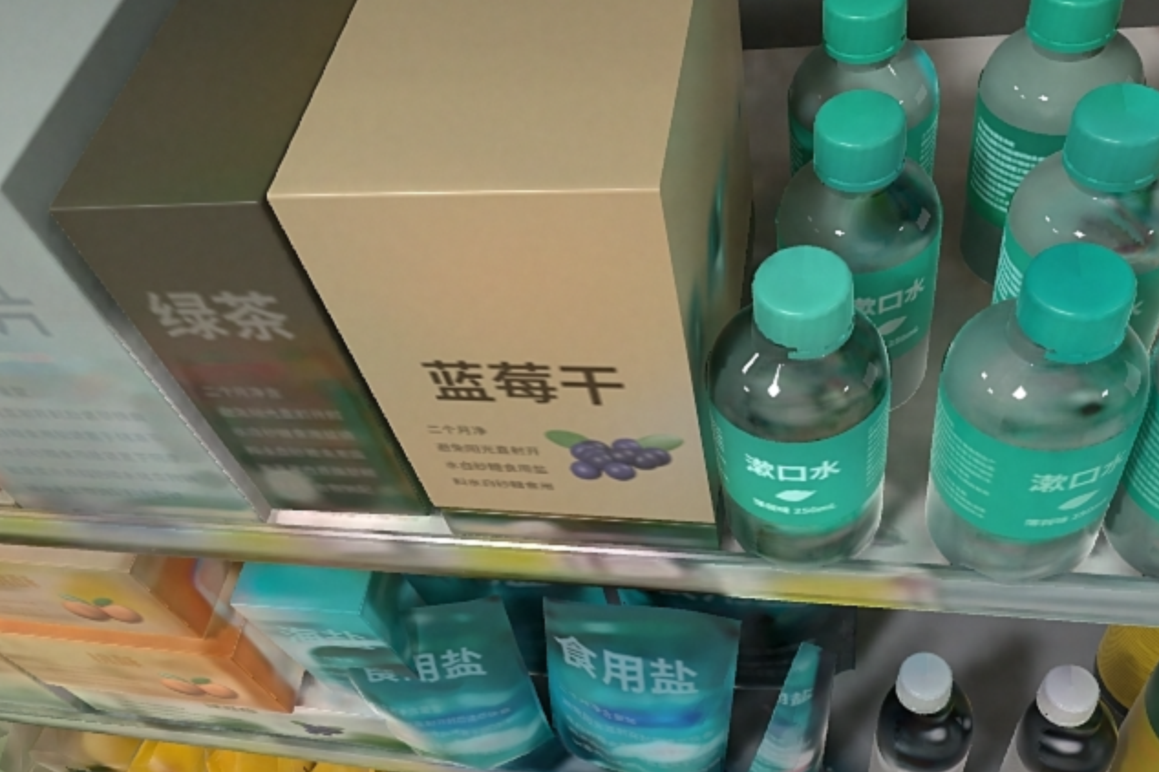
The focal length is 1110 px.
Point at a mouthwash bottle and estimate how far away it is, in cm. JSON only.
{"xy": [808, 352], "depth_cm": 37.3}
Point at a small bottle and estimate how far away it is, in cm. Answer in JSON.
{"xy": [1072, 747], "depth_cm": 61.1}
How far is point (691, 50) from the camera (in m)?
0.363
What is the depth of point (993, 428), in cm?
36.9
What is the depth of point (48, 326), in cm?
42.8
